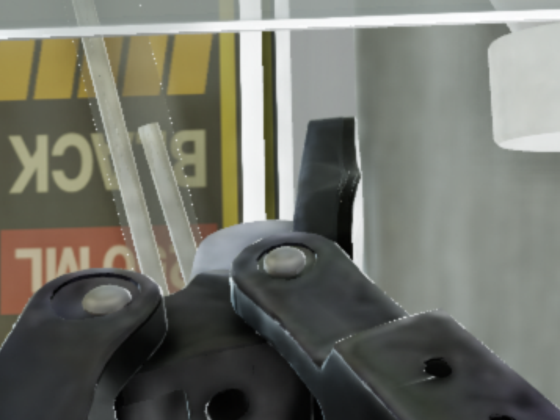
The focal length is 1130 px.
pixel (460, 367) depth (inches): 3.7
deeper of pixel (548, 174) and pixel (383, 380): pixel (548, 174)
estimated depth of pixel (94, 369) (inches): 4.2
